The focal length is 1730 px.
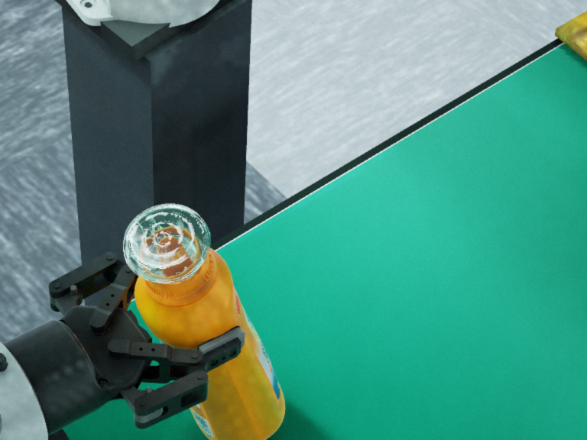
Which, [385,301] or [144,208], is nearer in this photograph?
[385,301]

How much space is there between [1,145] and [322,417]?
51.59 inches

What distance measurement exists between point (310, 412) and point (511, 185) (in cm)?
33.2

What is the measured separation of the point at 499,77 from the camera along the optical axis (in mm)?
1774

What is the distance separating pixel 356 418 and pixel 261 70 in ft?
4.54

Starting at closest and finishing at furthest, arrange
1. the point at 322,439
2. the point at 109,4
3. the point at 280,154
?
the point at 322,439 → the point at 109,4 → the point at 280,154

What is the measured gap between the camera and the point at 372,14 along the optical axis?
2908 mm

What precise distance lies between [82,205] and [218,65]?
0.31m

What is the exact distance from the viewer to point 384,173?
1679 mm

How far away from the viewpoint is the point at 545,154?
1705 mm

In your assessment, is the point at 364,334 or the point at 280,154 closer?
the point at 364,334

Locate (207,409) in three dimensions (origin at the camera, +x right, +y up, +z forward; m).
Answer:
(-0.069, -0.152, 1.385)

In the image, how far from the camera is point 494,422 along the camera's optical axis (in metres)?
1.50

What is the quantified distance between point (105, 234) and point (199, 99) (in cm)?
27.7

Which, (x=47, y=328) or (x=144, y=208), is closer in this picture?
(x=47, y=328)

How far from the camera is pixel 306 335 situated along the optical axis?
5.089ft

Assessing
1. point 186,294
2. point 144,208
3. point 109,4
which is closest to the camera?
point 186,294

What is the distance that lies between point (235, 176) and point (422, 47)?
3.104 ft

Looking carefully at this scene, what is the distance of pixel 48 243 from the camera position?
2563mm

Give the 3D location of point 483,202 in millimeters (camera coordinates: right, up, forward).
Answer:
(182, 16, 1661)

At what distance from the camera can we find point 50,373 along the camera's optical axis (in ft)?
4.03

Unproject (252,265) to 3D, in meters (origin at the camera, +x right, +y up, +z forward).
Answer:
(-0.038, -0.042, 1.599)

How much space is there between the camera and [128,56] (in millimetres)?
1720
